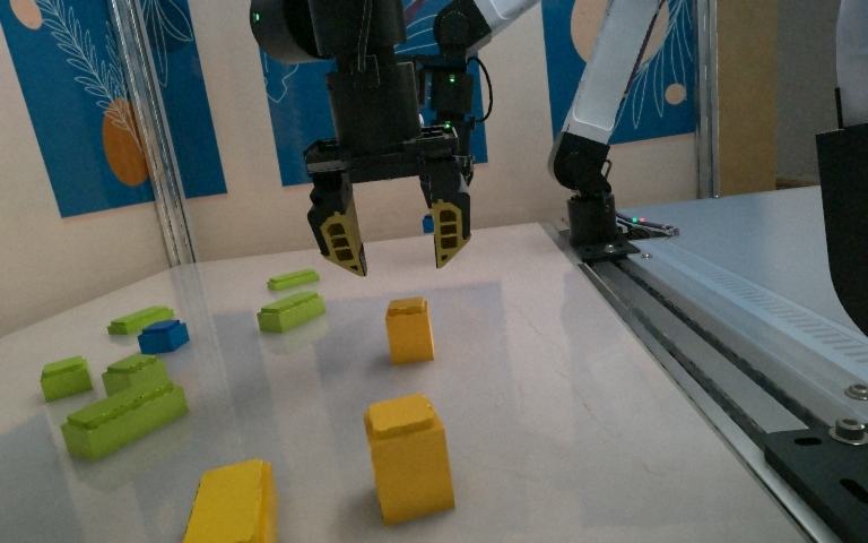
What's the biggest dimension of the small yellow-orange toy brick seen at [396, 432]? (Unit: millimeters)
=> 51
the small yellow-orange toy brick seen at [396, 432], width
(Unit: millimeters)
=> 32
Which one is more distant from the lens: the small green toy brick seen at [60, 375] or the small yellow-orange toy brick seen at [396, 432]?
=> small green toy brick
How far apart are the small yellow-orange toy brick seen at [396, 432] and the green toy brick seen at [300, 275] in real space, point to point? (Unit: millimeters)
=> 537
What's the distance between the small blue toy brick seen at [172, 335] and the small green toy brick seen at [60, 375]? (Unit: millimeters)
=> 100
